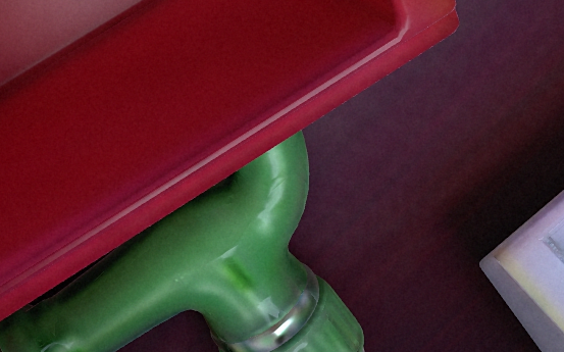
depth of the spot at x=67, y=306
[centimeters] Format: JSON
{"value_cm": 19.9}
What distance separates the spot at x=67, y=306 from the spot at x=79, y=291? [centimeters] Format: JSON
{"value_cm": 0.5}
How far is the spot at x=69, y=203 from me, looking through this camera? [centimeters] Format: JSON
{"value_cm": 13.3}
